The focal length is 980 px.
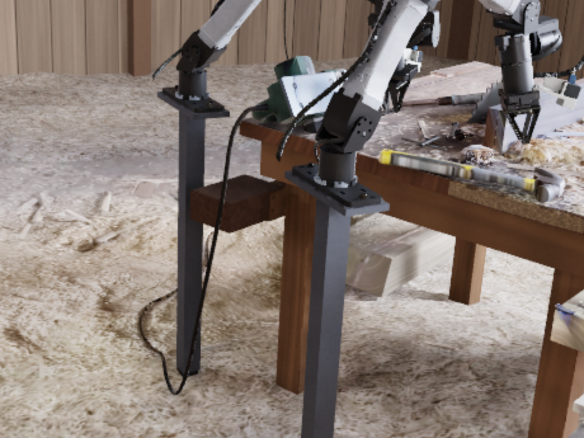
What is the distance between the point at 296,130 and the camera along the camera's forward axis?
6.751 ft

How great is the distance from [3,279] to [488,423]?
64.56 inches

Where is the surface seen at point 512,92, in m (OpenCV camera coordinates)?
(0.411, -0.237, 1.813)

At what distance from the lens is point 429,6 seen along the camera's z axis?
1.621 m

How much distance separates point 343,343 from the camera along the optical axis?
255.1cm

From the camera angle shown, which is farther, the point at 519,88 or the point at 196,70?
the point at 196,70

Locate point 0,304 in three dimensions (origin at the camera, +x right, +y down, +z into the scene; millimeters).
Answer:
(-832, 243, 2831)

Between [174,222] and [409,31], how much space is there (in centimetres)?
198.2

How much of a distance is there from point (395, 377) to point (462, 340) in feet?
1.018

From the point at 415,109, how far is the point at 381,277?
0.720 m

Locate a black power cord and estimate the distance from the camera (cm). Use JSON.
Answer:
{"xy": [184, 380], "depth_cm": 218.8}

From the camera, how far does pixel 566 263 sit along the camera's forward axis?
1.725 metres

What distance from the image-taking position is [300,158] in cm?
207.2

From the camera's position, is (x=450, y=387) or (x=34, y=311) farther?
(x=34, y=311)

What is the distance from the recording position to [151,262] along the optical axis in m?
3.168

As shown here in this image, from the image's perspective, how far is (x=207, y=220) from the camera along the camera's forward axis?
2100 millimetres

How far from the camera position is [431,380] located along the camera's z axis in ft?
7.511
